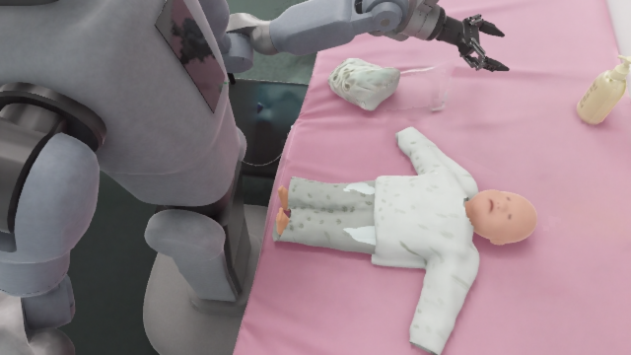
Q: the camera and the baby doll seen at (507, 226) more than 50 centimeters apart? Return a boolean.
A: True
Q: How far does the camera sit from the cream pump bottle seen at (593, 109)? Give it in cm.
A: Approx. 91 centimeters
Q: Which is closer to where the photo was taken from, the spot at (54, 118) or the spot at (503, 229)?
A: The spot at (54, 118)
